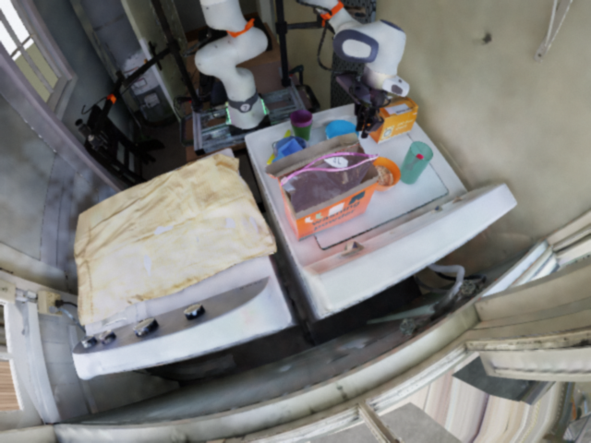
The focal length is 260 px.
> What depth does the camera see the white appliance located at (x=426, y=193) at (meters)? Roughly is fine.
The camera is separated from the white appliance located at (x=426, y=193) by 0.80 metres.
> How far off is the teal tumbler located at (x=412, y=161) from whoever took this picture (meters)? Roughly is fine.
In this image, the depth of the teal tumbler located at (x=412, y=161) is roughly 0.71 metres.
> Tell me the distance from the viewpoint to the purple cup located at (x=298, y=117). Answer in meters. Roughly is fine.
From the lens, the purple cup located at (x=298, y=117) is about 0.86 metres away.
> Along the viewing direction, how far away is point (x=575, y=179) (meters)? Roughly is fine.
Point (x=575, y=179) is at a depth of 0.39 metres.
